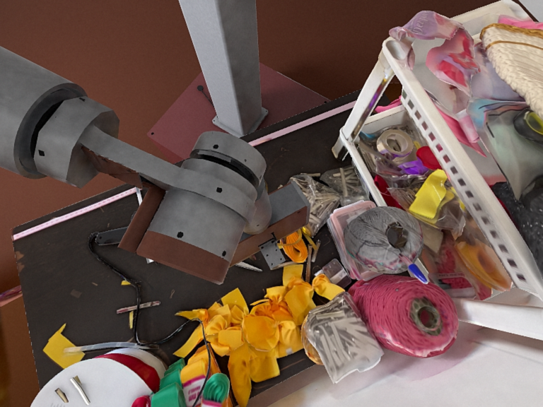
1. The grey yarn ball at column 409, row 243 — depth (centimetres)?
37.1 cm.
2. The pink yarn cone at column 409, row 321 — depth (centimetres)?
35.4 cm.
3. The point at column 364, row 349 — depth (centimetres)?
39.4 cm.
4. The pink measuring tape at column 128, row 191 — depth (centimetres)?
56.8 cm.
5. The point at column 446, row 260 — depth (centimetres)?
42.6 cm.
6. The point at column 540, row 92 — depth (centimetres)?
25.3 cm.
